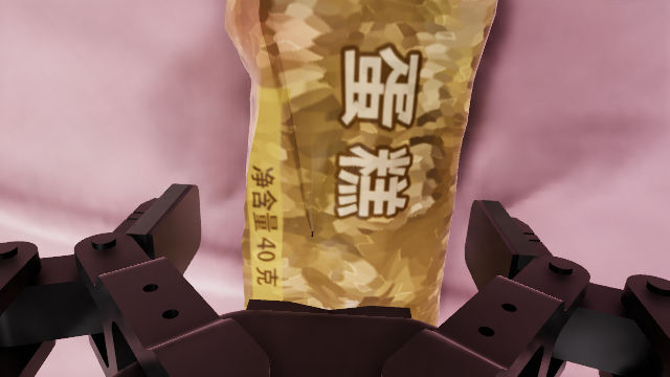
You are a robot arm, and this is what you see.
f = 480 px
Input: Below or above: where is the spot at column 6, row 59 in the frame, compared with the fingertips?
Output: above
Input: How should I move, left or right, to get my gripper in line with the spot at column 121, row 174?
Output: left
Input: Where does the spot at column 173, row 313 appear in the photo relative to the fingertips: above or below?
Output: below
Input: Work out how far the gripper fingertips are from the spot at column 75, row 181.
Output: roughly 9.0 cm
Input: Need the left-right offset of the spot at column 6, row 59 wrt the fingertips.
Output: left: 10.4 cm
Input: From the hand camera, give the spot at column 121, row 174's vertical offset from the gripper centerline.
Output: up: 0.9 cm
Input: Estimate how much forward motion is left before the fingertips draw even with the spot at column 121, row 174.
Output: roughly 1.0 cm
